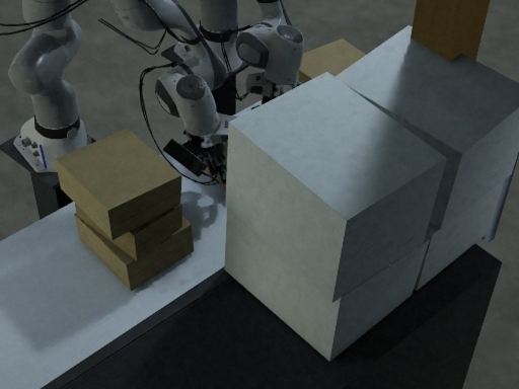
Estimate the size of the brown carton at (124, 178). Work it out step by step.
True size ≈ 22.5 cm
Opposite edges: (76, 204), (161, 158)
Size in the image = √((161 − 76)² + (204 − 158)²) = 97 px
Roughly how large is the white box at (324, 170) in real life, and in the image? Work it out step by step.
True size ≈ 45.9 cm
Opposite edges: (255, 108), (411, 250)
Size in the image = √((411 − 255)² + (250 − 108)²) = 211 px
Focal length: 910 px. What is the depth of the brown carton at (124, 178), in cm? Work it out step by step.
Depth = focal length × true size / size in the image = 910 × 22.5 / 97 = 211.1 cm
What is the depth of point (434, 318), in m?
2.153
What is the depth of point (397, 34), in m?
2.183
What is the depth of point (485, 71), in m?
2.090
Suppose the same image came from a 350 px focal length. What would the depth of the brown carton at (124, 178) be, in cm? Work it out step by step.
Depth = focal length × true size / size in the image = 350 × 22.5 / 97 = 81.2 cm
